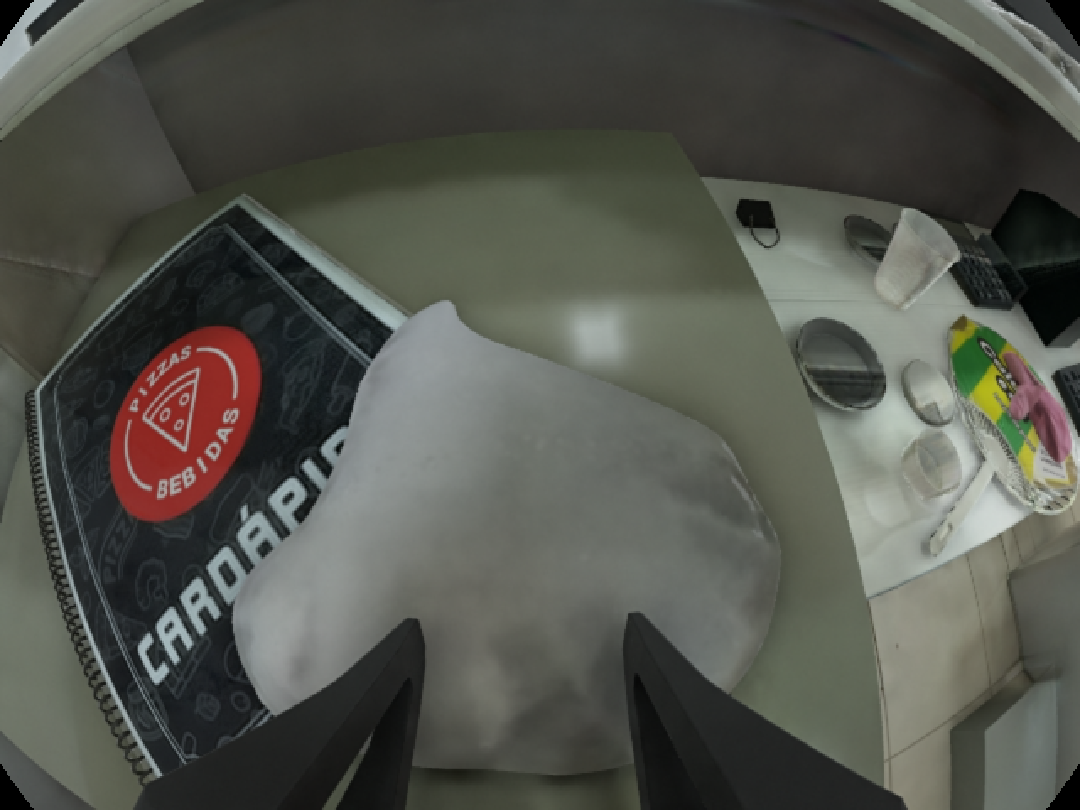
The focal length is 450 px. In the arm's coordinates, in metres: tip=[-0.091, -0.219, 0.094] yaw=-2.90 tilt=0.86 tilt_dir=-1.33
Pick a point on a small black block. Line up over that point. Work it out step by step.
Small black block: pixel (748, 208)
Going straight down, the gripper lands at: (523, 635)
Offset right in the image: about 0.214 m
Offset up in the image: about 0.363 m
Image right, in the arm's axes = (cos(yaw), sin(yaw)) = (cos(-2.90), sin(-2.90)) = (-0.971, -0.239)
Image up, in the arm's axes = (-sin(yaw), cos(yaw)) = (0.239, -0.971)
Move = offset right * image right + offset up * image up = 0.214 * (-0.971, -0.239) + 0.363 * (0.239, -0.971) = (-0.121, -0.404) m
New position = tip + move = (-0.091, -0.219) + (-0.121, -0.404) = (-0.212, -0.623) m
Length of the move = sqrt((-0.121)^2 + (-0.404)^2) = 0.422 m
Lined up to begin with (within 0.02 m)? 0.422 >= 0.02, so no
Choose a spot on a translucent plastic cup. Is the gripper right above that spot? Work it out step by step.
Translucent plastic cup: pixel (927, 260)
Going straight down, the gripper lands at: (523, 635)
Offset right in the image: about 0.351 m
Offset up in the image: about 0.248 m
Image right, in the arm's axes = (cos(yaw), sin(yaw)) = (cos(-2.90), sin(-2.90)) = (-0.971, -0.239)
Image up, in the arm's axes = (-sin(yaw), cos(yaw)) = (0.239, -0.971)
Move = offset right * image right + offset up * image up = 0.351 * (-0.971, -0.239) + 0.248 * (0.239, -0.971) = (-0.282, -0.325) m
New position = tip + move = (-0.091, -0.219) + (-0.282, -0.325) = (-0.373, -0.544) m
Length of the move = sqrt((-0.282)^2 + (-0.325)^2) = 0.430 m
Lined up (within 0.02 m)? 0.430 >= 0.02, so no
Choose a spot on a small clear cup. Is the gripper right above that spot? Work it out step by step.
Small clear cup: pixel (928, 461)
Going straight down, the gripper lands at: (523, 635)
Offset right in the image: about 0.317 m
Offset up in the image: about 0.090 m
Image right, in the arm's axes = (cos(yaw), sin(yaw)) = (cos(-2.90), sin(-2.90)) = (-0.971, -0.239)
Image up, in the arm's axes = (-sin(yaw), cos(yaw)) = (0.239, -0.971)
Move = offset right * image right + offset up * image up = 0.317 * (-0.971, -0.239) + 0.090 * (0.239, -0.971) = (-0.286, -0.163) m
New position = tip + move = (-0.091, -0.219) + (-0.286, -0.163) = (-0.377, -0.382) m
Length of the move = sqrt((-0.286)^2 + (-0.163)^2) = 0.329 m
Lined up (within 0.02 m)? 0.329 >= 0.02, so no
